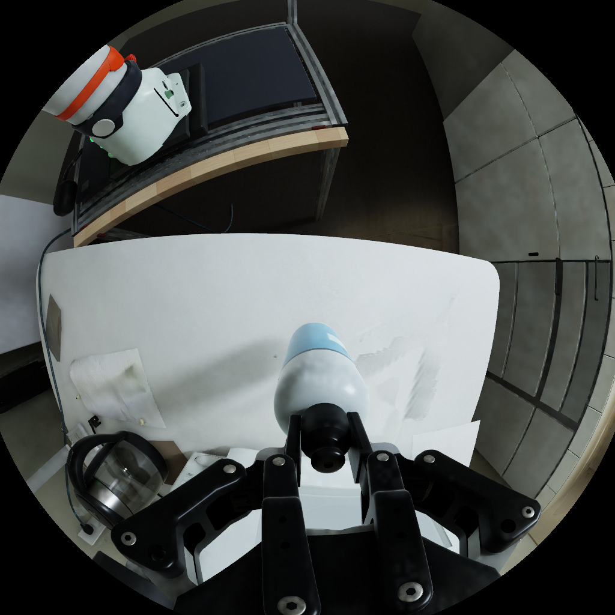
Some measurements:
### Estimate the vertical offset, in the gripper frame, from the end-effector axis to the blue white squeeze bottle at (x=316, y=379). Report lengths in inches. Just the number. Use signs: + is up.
1.1

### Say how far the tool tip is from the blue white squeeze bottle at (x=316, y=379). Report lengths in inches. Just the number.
1.1

